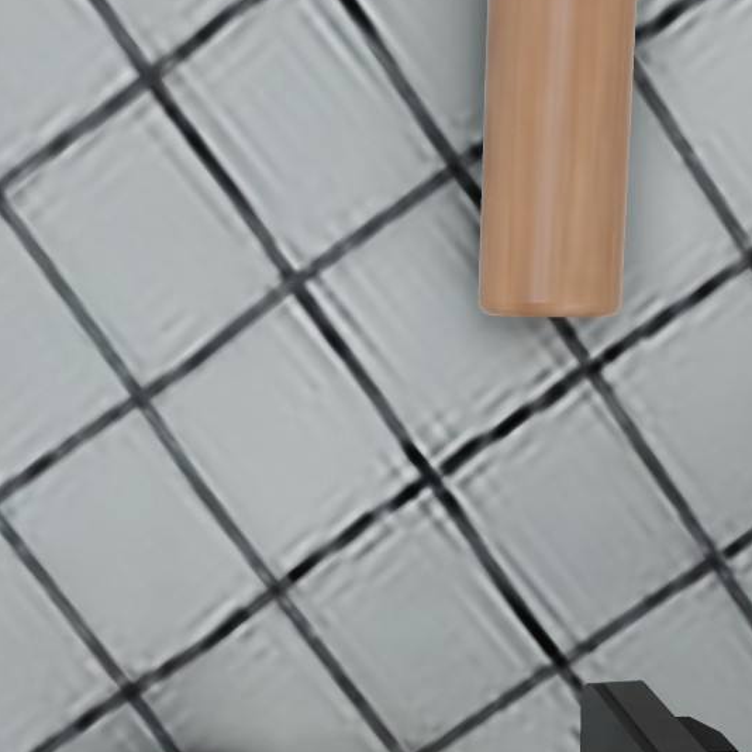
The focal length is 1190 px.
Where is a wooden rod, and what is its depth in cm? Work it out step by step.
Pixel: (587, 49)
Edge pixels: (484, 122), (630, 127)
Apparent size = √((630 - 484)² + (127 - 122)²) = 146 px
Actual size ≈ 2.5 cm
Distance from the camera = focal length · actual size / apparent size = 1190 · 2.5 / 146 = 20.4 cm
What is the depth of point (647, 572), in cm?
24.3
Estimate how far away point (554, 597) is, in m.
0.24
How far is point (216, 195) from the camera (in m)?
0.23
